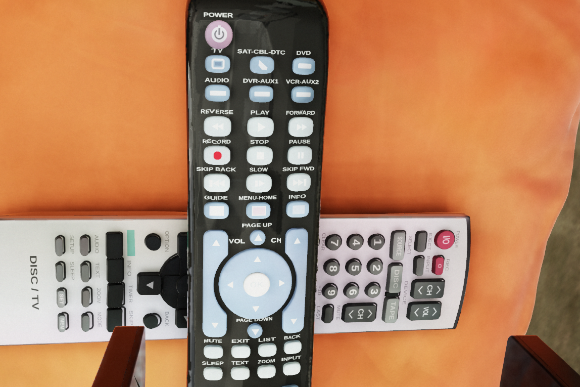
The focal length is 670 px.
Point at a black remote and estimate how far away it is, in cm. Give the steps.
Pixel: (249, 170)
Edges: (187, 245), (318, 245)
Span in the image = 318 − 187 = 131 px
Actual span ≈ 4.6 cm
Depth = focal length × actual span / span in the image = 670 × 4.6 / 131 = 23.5 cm
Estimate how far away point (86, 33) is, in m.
0.246
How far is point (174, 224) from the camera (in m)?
0.254
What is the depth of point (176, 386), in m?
0.291
